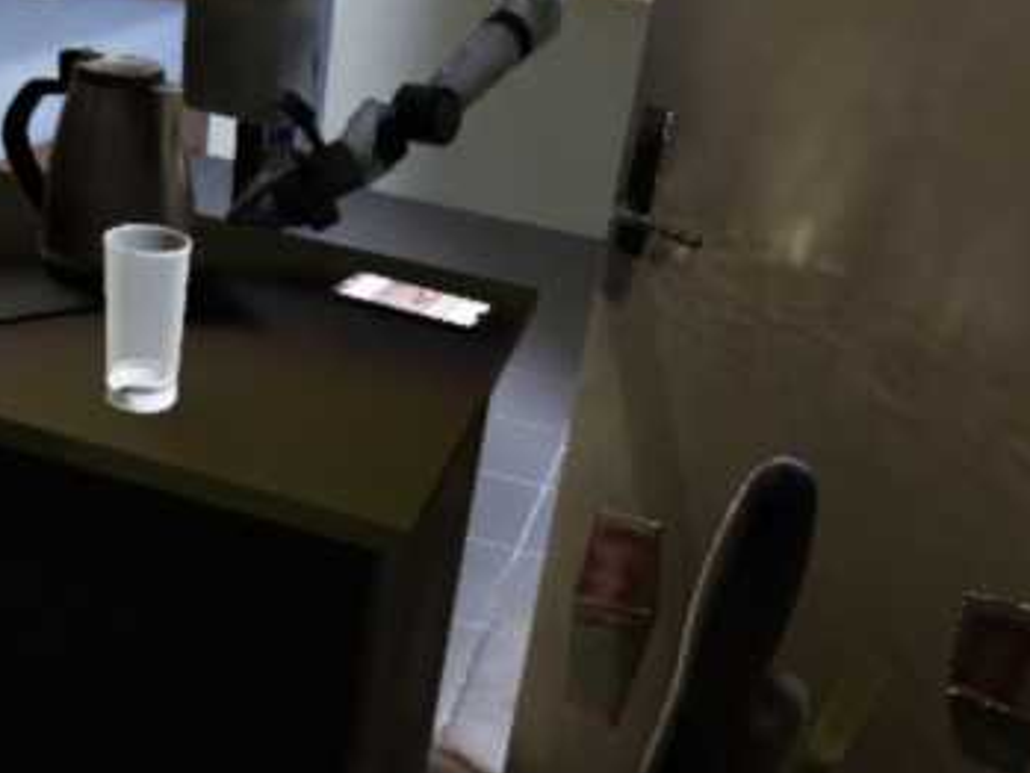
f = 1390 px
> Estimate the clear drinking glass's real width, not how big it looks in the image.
0.06 m.
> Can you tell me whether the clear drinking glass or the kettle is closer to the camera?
The clear drinking glass.
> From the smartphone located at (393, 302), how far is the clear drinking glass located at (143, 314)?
0.38 m.
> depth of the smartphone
1.42 m.
